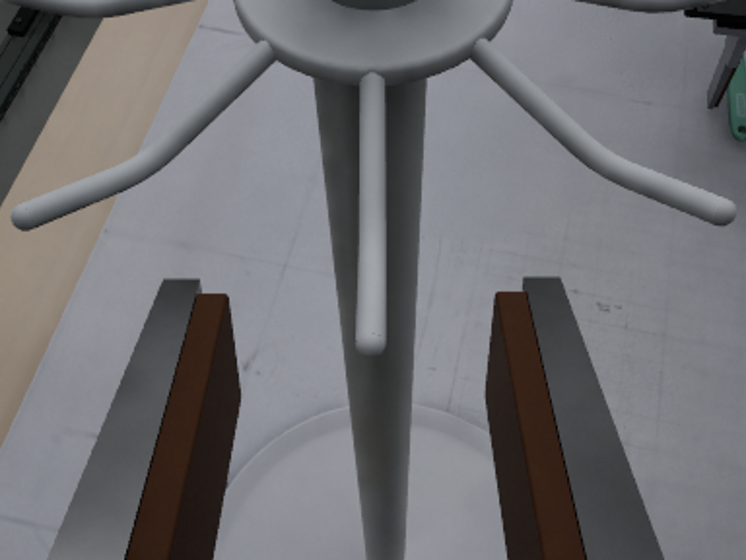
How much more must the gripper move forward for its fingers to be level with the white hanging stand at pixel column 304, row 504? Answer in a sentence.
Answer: The fingertips would draw even with the white hanging stand after a forward move of 248 mm.
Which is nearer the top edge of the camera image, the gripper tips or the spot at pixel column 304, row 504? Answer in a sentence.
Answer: The gripper tips are closer to the top edge than the spot at pixel column 304, row 504.
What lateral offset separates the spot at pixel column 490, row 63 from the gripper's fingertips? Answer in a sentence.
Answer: The left/right displacement of the spot at pixel column 490, row 63 relative to the tool tip is 16 mm right.
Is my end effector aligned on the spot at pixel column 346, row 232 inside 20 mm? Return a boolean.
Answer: False
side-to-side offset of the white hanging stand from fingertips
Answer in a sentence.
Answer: The arm's lateral step to align the jaws with the white hanging stand is 39 mm left.
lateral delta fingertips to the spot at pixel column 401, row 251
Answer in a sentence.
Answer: Measured sideways from the fingers, the position of the spot at pixel column 401, row 251 is 6 mm right.
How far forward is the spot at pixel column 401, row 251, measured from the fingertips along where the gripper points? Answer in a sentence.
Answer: Ignoring sideways offset, the spot at pixel column 401, row 251 is ahead of the fingertips along the gripper's axis by 71 mm.
